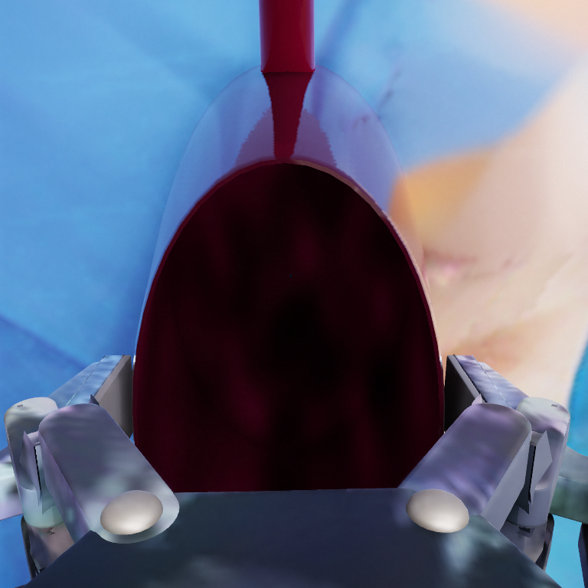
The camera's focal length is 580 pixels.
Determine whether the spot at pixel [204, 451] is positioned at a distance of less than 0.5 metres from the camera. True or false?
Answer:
True.
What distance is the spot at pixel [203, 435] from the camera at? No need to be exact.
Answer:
0.24 metres.
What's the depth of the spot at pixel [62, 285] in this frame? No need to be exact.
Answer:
0.27 metres.
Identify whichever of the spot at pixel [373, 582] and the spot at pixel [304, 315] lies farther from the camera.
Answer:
The spot at pixel [304, 315].
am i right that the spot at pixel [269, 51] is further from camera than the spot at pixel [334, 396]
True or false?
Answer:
False.
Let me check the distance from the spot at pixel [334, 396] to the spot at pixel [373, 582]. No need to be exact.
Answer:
0.23 metres.
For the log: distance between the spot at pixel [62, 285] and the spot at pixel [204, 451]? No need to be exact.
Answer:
0.11 metres.
